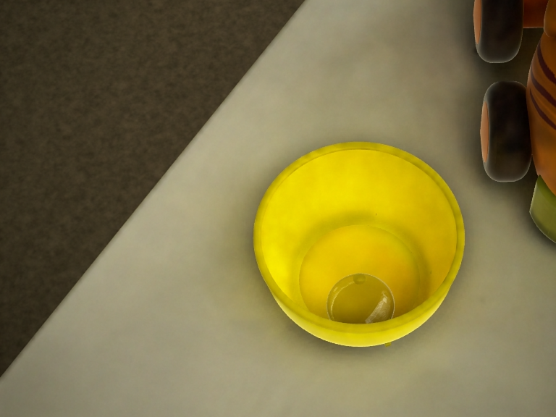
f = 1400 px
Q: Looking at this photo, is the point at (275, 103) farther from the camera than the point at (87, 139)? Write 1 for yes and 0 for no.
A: 0
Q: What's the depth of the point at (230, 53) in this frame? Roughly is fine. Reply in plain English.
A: Roughly 148 centimeters from the viewpoint.
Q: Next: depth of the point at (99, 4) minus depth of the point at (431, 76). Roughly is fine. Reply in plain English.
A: Estimated 107 centimeters.
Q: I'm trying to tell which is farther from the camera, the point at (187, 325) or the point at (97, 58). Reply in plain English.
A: The more distant is the point at (97, 58).
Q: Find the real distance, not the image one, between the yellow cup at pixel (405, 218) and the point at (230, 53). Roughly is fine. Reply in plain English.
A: The distance is about 108 centimeters.
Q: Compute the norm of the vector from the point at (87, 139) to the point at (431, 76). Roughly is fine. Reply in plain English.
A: Around 103 centimeters.
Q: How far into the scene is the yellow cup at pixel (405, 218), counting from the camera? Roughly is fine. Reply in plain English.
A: Approximately 42 centimeters.
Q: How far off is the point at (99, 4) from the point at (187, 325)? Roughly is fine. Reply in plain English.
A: Estimated: 115 centimeters.
